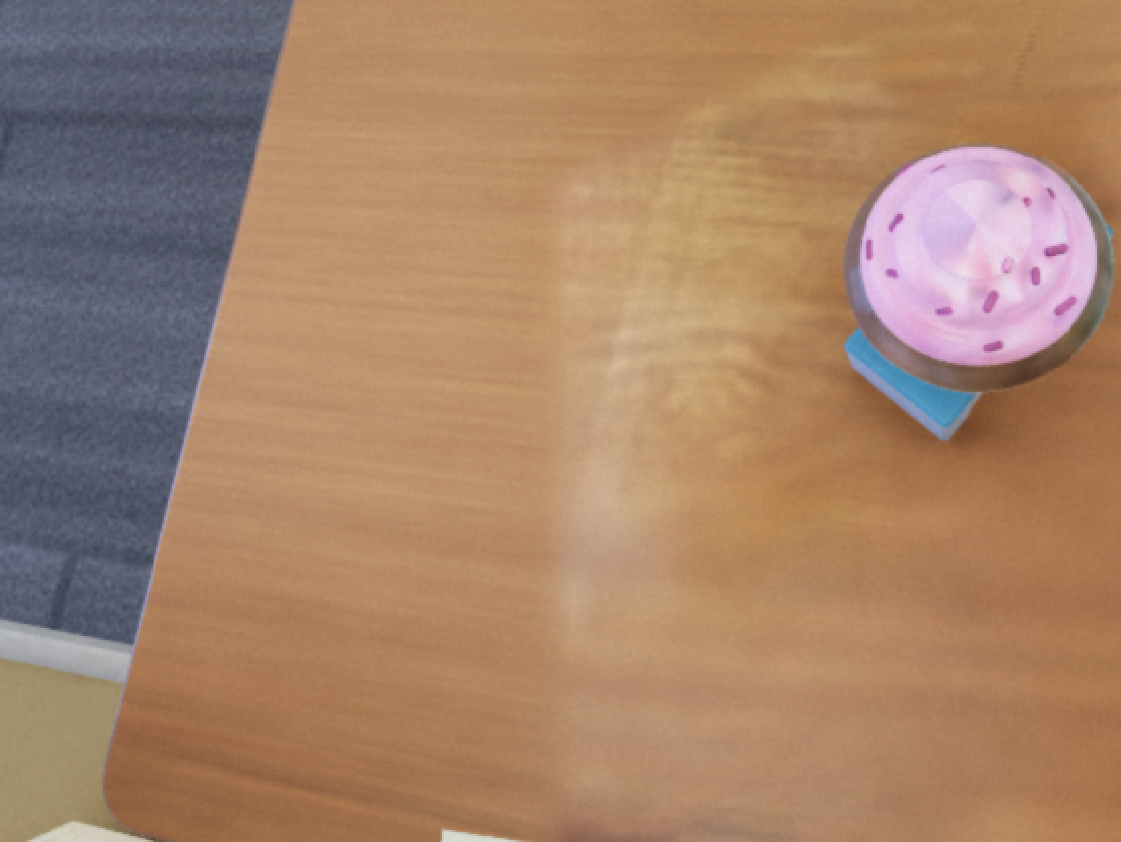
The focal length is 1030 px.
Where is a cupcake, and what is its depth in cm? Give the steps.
Pixel: (977, 248)
Edge pixels: (844, 267), (1113, 267)
Apparent span = 1113 - 844 = 269 px
Real span ≈ 5.3 cm
Depth = focal length × real span / apparent span = 1030 × 5.3 / 269 = 20.3 cm
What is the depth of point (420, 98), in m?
0.322
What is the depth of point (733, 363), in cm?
27.7
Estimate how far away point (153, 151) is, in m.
1.230
